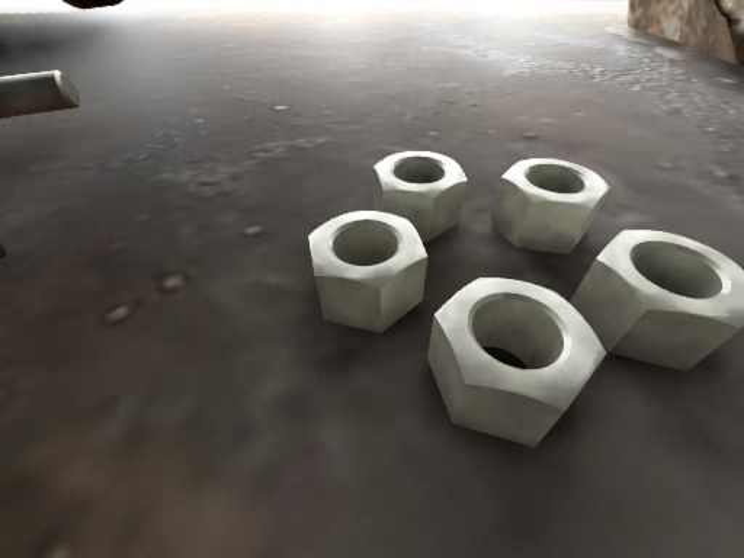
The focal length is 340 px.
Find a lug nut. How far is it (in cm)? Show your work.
Pixel: (377, 252)
Endpoints: (361, 210), (382, 332)
Size in pixels = sqrt((382 - 361)^2 + (332 - 210)^2) = 124 px
Actual size: about 2.4 cm
Distance = focal length * actual size / size in pixels = 340 * 2.4 / 124 = 6.6 cm
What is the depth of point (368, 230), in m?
0.07
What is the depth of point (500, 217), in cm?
8.0
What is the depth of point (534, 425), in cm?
4.3
